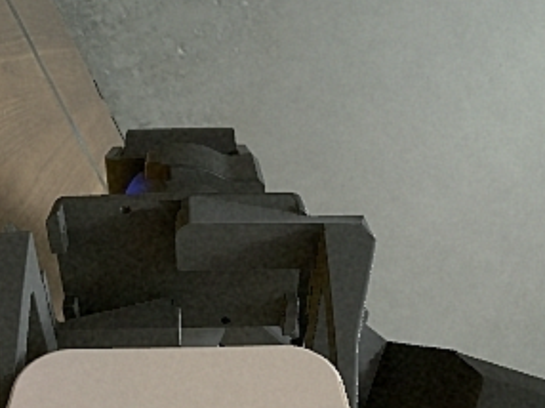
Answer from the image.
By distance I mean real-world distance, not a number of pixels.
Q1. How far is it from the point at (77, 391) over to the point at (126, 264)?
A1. 85 mm

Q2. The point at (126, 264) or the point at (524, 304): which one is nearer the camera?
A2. the point at (126, 264)

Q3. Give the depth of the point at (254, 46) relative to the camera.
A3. 819 mm

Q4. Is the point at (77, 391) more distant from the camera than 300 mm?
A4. no

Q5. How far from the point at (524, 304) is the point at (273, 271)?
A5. 962 mm

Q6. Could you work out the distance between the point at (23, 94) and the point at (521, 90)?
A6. 796 mm

